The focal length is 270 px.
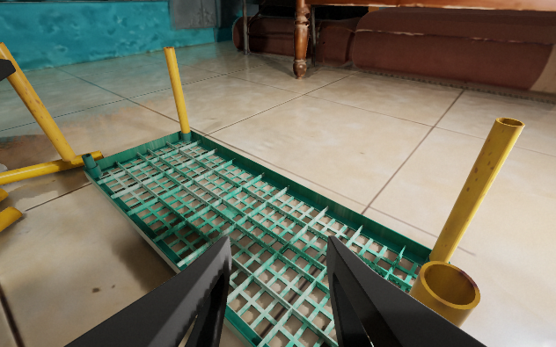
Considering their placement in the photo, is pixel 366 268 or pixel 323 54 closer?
pixel 366 268

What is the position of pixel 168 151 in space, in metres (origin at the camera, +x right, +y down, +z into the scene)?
(-0.237, -0.047, 0.575)

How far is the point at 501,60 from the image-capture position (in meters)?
0.878

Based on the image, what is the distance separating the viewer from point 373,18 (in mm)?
1078

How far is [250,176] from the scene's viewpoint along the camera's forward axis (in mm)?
499

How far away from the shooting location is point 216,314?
9.4 cm

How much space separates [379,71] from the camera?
45.37 inches

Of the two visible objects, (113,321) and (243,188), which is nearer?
(113,321)

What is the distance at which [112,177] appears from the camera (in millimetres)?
486

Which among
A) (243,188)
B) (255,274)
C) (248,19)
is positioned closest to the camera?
(255,274)

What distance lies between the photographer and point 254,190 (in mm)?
464

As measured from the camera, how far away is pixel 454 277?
0.105 metres

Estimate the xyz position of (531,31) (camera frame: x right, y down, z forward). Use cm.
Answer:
(77.1, -43.4, 81.6)

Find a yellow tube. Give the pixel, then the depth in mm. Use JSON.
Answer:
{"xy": [25, 172], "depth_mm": 484}

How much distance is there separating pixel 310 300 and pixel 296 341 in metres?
0.045

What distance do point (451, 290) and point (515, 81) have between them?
110.1 centimetres

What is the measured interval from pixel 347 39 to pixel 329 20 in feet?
0.528

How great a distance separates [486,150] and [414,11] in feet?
3.483
